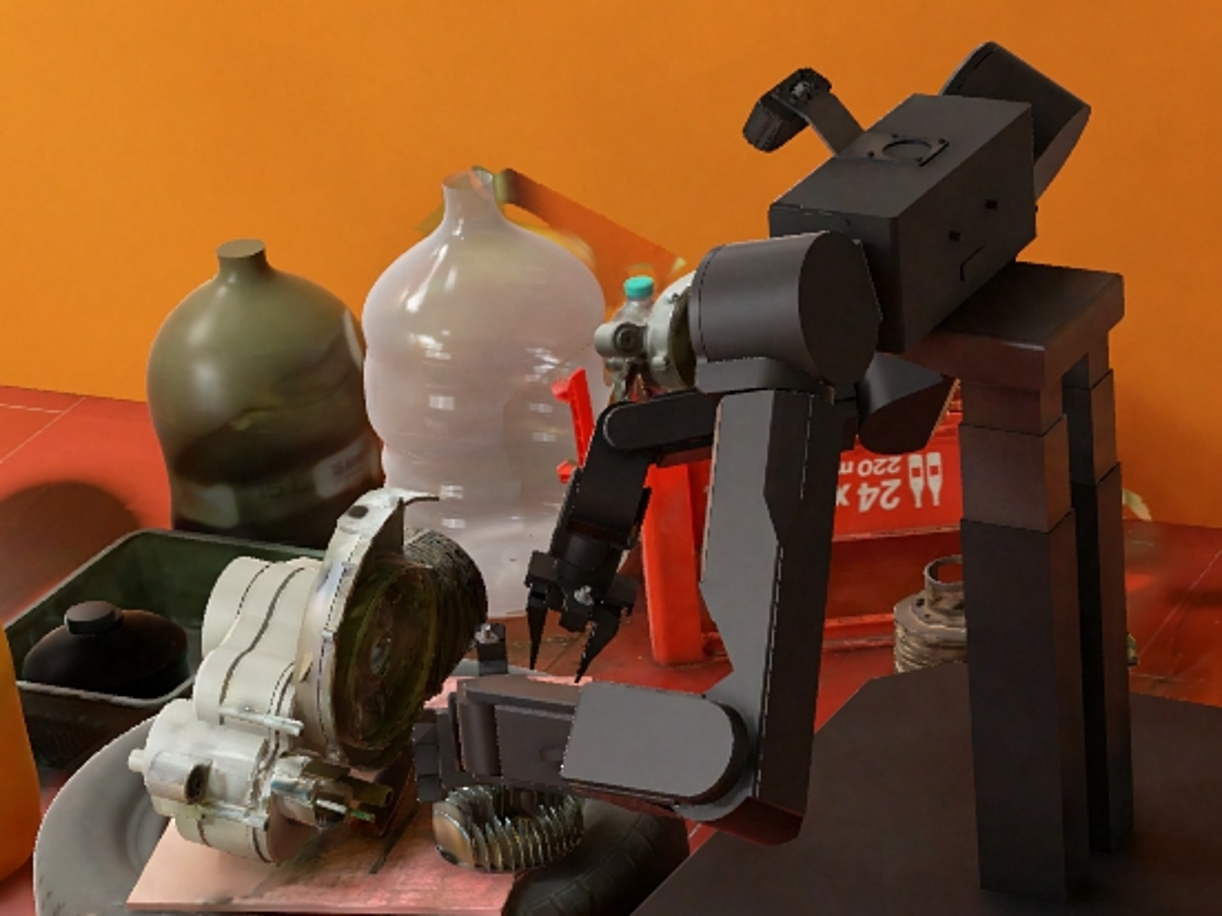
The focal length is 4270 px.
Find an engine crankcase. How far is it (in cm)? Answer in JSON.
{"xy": [296, 708], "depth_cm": 375.8}
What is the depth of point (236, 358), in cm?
465.7
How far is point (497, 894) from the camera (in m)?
3.76
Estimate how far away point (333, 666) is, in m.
3.72
